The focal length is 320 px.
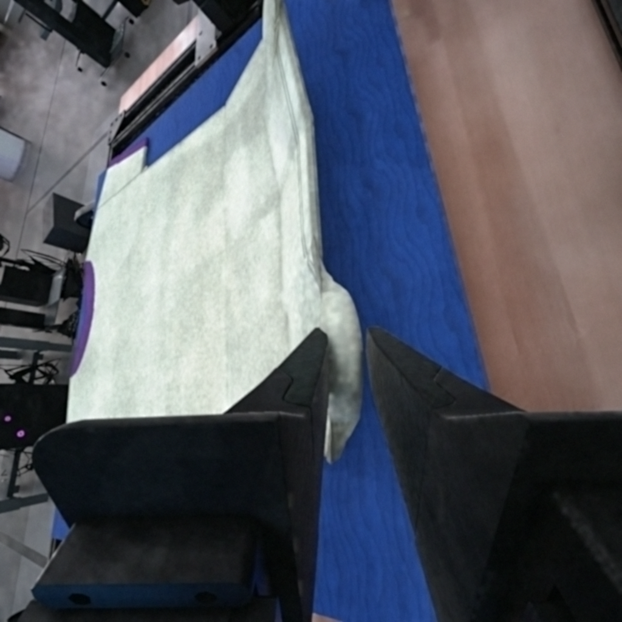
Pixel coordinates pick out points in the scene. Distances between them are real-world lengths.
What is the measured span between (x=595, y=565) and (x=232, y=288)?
24.8 cm

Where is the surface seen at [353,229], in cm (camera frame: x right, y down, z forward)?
(2.8, -5.3, 21.1)

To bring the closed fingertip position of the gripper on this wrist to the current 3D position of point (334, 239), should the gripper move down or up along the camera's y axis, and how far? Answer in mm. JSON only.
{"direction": "up", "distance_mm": 59}

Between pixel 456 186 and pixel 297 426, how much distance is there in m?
0.275

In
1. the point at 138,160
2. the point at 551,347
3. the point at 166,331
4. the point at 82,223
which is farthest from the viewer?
the point at 82,223

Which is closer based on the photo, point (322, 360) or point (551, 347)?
point (322, 360)

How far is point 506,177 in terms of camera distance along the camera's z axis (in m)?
0.243

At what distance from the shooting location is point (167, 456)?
0.119 ft

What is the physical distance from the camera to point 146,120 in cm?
62.0

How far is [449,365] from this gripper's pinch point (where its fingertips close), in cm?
8.0

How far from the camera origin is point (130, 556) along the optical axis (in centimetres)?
3.7

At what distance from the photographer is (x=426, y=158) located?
191 mm

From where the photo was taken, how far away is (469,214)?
253mm

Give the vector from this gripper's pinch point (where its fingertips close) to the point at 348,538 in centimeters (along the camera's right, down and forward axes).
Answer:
(1.0, 11.0, 6.3)

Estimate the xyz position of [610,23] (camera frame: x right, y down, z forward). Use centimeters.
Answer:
(20.4, -19.6, 22.0)

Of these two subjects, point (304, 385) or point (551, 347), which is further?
point (551, 347)

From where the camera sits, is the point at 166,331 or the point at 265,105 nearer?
the point at 265,105

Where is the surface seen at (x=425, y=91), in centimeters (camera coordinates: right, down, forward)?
(10.5, -20.2, 29.8)

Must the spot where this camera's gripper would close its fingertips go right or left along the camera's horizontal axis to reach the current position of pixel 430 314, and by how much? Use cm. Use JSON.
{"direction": "right", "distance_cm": 5.3}

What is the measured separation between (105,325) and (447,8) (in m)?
0.480

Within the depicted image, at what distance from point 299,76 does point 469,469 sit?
19.1cm

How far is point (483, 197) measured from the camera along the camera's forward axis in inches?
9.81

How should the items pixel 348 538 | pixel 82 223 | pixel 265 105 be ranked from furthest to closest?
pixel 82 223, pixel 265 105, pixel 348 538

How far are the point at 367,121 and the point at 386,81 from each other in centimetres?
2.9

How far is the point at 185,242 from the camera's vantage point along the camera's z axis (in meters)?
0.315

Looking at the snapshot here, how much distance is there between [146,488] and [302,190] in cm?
14.8

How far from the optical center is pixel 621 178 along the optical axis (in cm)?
20.4
